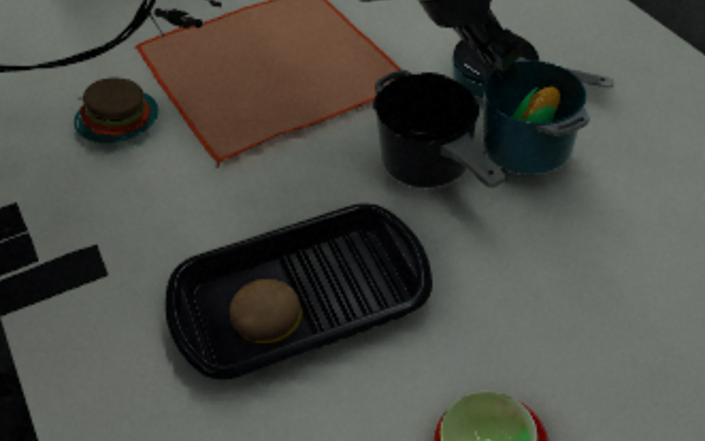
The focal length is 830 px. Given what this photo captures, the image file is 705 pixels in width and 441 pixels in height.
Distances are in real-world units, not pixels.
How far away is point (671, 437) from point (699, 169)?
35.9cm

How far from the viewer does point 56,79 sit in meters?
1.112

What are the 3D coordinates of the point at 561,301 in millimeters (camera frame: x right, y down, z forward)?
(211, 82, 828)

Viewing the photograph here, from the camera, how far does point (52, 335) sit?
837mm

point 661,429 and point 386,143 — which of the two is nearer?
point 661,429

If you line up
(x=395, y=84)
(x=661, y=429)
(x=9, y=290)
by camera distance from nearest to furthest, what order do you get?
(x=661, y=429), (x=9, y=290), (x=395, y=84)

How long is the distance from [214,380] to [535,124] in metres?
0.414

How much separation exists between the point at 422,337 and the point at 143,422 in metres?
0.266

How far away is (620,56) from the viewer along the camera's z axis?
109.5cm

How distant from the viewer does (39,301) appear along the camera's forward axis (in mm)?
866

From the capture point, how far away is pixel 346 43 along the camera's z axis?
44.79 inches

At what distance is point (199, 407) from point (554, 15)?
744 millimetres

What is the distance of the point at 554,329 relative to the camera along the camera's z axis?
806 millimetres

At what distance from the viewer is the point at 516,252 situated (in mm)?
874

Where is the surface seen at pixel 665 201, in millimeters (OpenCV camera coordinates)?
(354, -21, 912)

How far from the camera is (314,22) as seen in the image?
3.855 feet

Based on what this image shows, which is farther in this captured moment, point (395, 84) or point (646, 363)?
point (395, 84)

